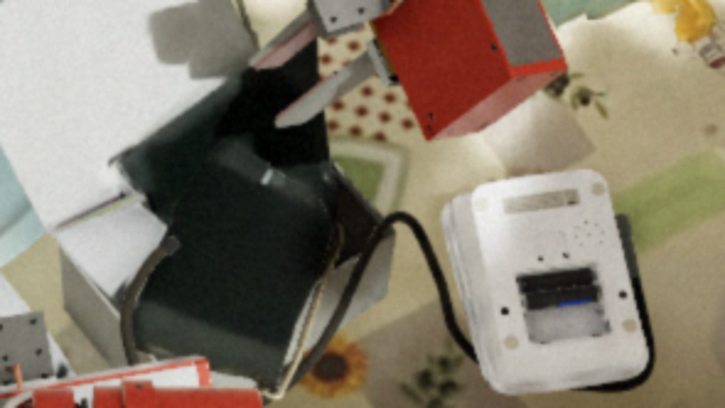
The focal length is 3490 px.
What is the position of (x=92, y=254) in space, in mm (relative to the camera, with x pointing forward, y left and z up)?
(1935, 150, -28)

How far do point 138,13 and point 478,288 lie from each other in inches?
9.75

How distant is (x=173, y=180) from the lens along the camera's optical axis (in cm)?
196.3

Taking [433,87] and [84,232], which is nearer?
[433,87]

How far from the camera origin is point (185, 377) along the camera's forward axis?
1600mm

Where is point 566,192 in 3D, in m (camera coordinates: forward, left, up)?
(1.995, -0.117, 0.006)

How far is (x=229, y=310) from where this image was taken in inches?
75.15

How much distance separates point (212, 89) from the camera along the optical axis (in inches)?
77.60

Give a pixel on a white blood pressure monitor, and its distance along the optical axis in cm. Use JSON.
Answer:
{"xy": [576, 232], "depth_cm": 198.7}

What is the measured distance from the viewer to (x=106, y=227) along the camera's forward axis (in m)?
1.95

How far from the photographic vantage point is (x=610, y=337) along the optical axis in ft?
6.45

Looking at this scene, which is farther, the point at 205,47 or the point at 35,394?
the point at 205,47

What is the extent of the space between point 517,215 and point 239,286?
175 millimetres

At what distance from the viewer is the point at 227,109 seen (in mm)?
1955

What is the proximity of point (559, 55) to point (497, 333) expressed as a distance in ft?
0.79

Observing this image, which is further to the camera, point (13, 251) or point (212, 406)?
point (13, 251)

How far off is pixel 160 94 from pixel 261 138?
6.2 cm

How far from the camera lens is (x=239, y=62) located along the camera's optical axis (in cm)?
197.7
